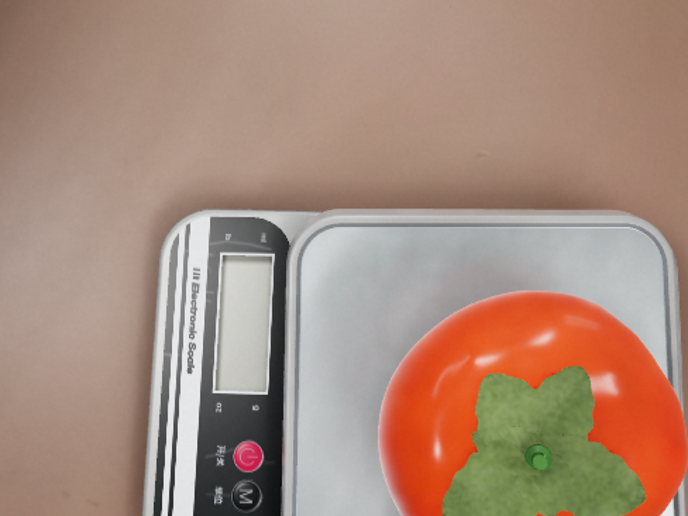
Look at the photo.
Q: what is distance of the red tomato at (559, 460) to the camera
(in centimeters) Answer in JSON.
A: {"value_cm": 18.2}
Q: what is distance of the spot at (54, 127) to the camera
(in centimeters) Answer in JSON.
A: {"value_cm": 30.3}
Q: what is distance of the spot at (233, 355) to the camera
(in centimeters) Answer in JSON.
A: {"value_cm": 26.9}
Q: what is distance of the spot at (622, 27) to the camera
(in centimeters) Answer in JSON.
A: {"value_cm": 29.6}
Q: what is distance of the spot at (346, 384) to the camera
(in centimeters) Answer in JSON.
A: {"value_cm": 25.0}
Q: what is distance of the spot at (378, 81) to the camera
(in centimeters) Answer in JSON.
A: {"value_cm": 29.9}
